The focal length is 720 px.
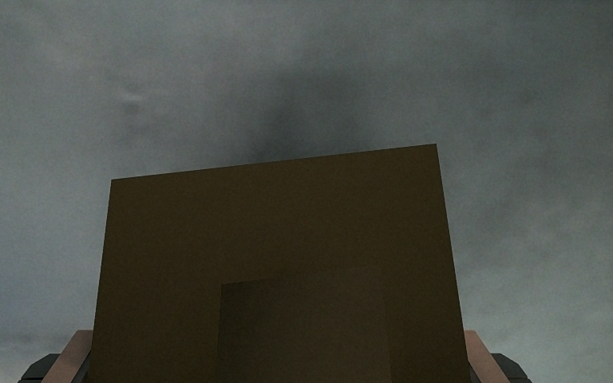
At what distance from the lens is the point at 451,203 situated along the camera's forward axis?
0.216m

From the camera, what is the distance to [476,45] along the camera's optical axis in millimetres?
182

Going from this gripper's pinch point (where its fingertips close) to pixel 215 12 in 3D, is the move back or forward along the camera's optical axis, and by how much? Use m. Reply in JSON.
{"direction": "forward", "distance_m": 0.024}

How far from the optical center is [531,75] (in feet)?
0.617

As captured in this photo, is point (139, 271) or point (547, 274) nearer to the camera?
point (139, 271)

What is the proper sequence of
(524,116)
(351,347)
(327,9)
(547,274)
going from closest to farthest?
(351,347), (327,9), (524,116), (547,274)

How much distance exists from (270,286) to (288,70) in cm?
7.2

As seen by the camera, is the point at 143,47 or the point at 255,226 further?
the point at 143,47

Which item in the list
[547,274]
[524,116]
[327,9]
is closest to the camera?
[327,9]

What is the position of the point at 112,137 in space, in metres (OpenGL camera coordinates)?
(-0.053, 0.015, -0.198)

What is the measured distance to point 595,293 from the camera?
0.795 ft

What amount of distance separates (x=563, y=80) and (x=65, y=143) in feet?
0.443

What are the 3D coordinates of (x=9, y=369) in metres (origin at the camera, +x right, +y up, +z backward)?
(-0.108, -0.065, -0.262)

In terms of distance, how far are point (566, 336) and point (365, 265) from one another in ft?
0.496

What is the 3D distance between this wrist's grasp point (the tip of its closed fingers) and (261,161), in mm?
71

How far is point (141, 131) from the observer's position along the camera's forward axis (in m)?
0.197

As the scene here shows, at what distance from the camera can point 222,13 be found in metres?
0.175

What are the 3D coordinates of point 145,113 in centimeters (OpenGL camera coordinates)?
(-4.3, 2.1, -19.3)

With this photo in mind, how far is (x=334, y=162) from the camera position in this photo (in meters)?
0.143

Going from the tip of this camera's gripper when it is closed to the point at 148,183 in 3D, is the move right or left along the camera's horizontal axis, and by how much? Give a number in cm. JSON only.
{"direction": "left", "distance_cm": 2.5}

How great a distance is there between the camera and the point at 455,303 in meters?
0.129

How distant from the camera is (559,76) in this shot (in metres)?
0.188

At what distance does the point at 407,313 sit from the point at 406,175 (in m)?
0.028

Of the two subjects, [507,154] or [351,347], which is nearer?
[351,347]

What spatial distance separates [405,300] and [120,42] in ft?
0.324

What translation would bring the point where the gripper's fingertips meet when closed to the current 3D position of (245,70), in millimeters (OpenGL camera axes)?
(-10, 69, -35)

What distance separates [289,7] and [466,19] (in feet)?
0.144
